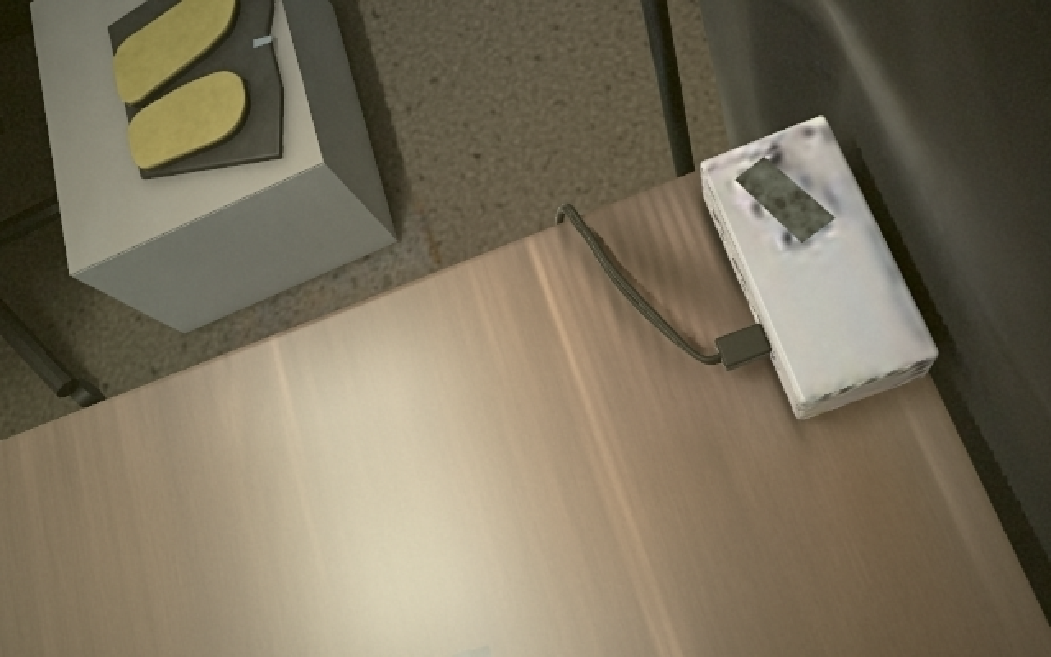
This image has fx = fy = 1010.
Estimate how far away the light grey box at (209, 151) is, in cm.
147.2
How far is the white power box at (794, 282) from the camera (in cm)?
52.8
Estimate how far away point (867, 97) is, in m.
0.50
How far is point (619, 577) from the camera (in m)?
0.53
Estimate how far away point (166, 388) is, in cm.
62.6
